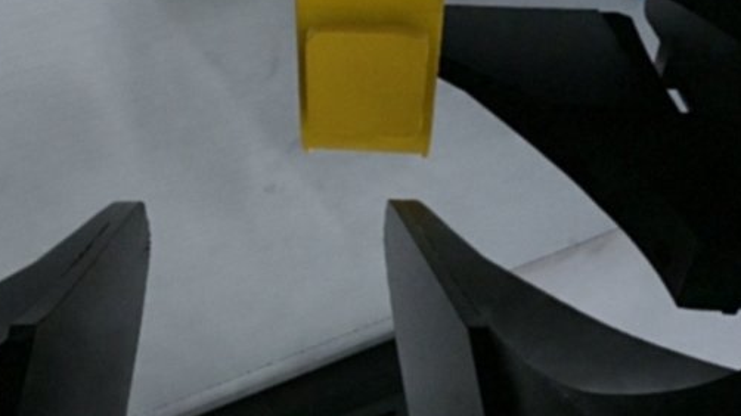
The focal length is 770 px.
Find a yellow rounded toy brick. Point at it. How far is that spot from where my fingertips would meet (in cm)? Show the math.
Where the fingertips would meet: at (258, 193), depth ≈ 14.4 cm
Yellow rounded toy brick: at (377, 16), depth ≈ 16.6 cm
Ahead = object depth − fingertip depth = 16.6 − 14.4 = 2.2 cm
Right of the fingertips ≈ 2.5 cm
Down from the fingertips ≈ -3.9 cm
Total distance = √(ahead² + right² + down²) = √(2.2² + 2.5² + (-3.9)²) = 5.1 cm
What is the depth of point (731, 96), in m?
0.17
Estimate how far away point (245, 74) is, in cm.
25.6
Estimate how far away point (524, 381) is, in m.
0.08
